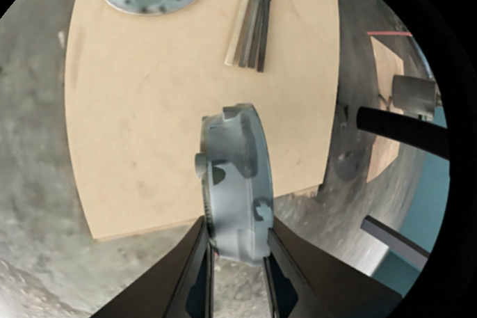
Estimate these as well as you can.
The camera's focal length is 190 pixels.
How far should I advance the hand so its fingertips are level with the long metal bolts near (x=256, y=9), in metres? 0.134 metres
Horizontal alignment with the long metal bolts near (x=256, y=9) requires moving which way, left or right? right
